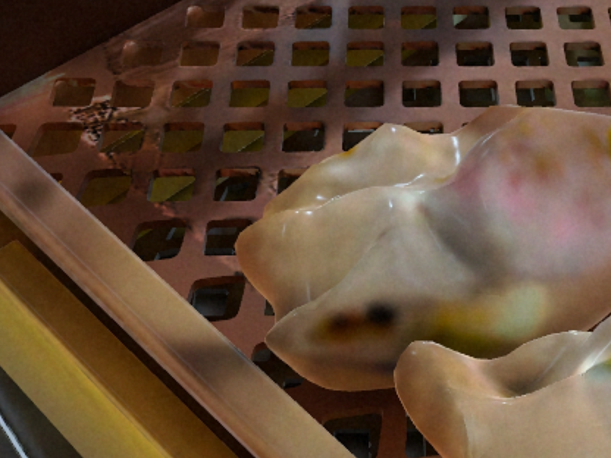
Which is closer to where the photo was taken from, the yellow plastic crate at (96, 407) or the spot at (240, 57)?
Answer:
Should be the yellow plastic crate at (96, 407).
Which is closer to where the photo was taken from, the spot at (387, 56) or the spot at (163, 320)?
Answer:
Should be the spot at (163, 320).
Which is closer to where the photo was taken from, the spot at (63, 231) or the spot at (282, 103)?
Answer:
Should be the spot at (63, 231).
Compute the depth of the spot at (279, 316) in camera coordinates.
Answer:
About 28.9 centimetres.
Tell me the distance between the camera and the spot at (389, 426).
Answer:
31.0 centimetres.
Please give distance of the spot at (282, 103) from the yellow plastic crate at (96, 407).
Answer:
Straight line: 16.6 centimetres.
